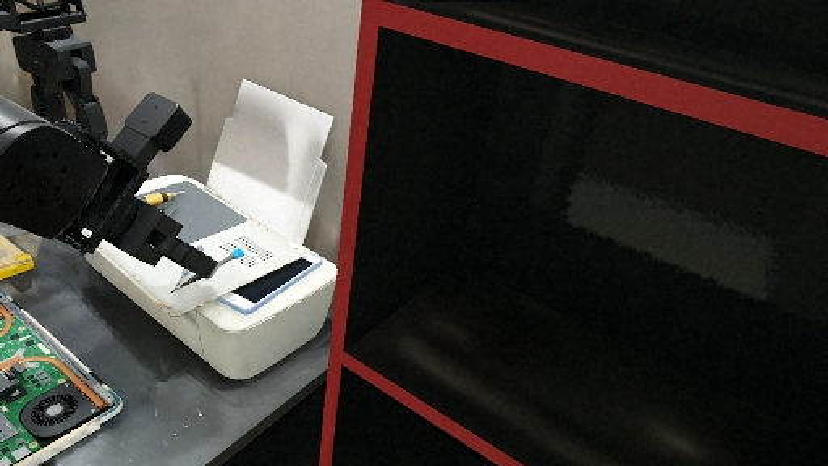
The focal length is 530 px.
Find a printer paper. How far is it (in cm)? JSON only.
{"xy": [254, 183], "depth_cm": 90.0}
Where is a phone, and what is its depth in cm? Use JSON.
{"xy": [261, 288], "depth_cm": 74.2}
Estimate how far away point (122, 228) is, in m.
0.538
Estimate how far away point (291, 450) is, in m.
0.835
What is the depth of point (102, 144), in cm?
49.0
